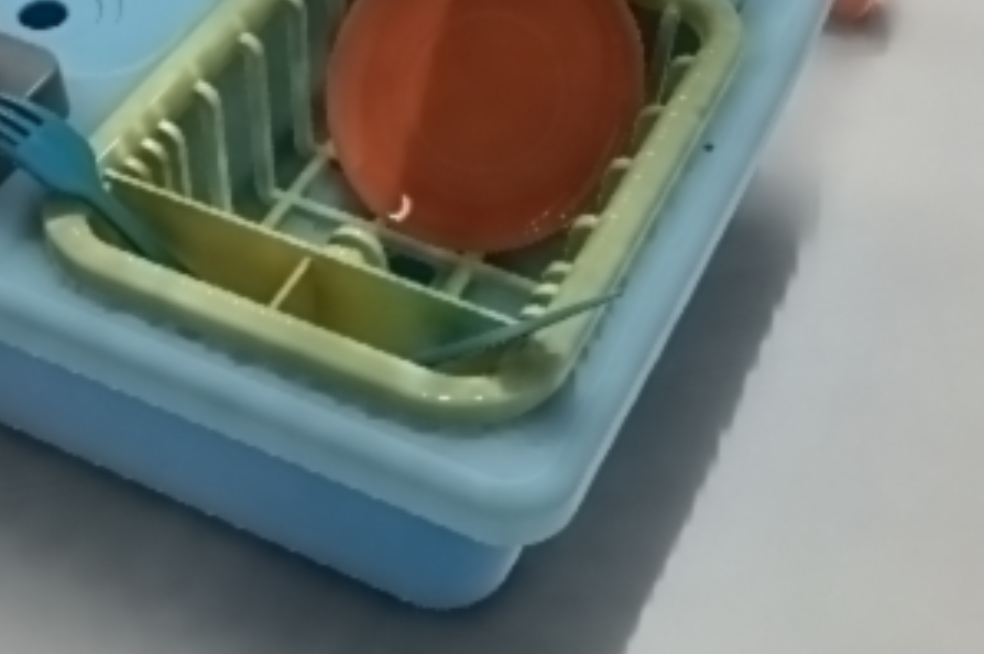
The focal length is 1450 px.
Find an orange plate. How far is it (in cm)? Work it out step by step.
Pixel: (437, 117)
Edges: (326, 89), (643, 89)
Span in pixels = 643 - 326 = 317 px
Physical span ≈ 9.8 cm
Depth = focal length · physical span / span in pixels = 1450 · 9.8 / 317 = 44.8 cm
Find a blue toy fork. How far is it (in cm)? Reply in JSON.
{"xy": [44, 146], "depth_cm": 36.4}
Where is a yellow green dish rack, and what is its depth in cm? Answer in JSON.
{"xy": [321, 318], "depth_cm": 37.4}
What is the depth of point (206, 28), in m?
0.413
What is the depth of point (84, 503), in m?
0.435
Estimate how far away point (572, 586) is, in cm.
42.1
